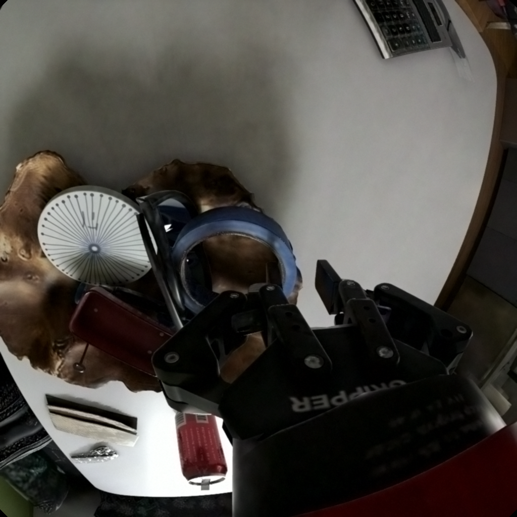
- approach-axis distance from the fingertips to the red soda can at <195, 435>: 1.5 centimeters
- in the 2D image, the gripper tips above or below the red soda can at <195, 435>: above
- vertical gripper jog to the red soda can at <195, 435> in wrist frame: down: 25.9 centimeters
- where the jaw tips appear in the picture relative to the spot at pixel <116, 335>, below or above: above
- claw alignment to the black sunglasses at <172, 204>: left: 8.7 centimeters; up: 4.7 centimeters
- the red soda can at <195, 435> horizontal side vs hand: left
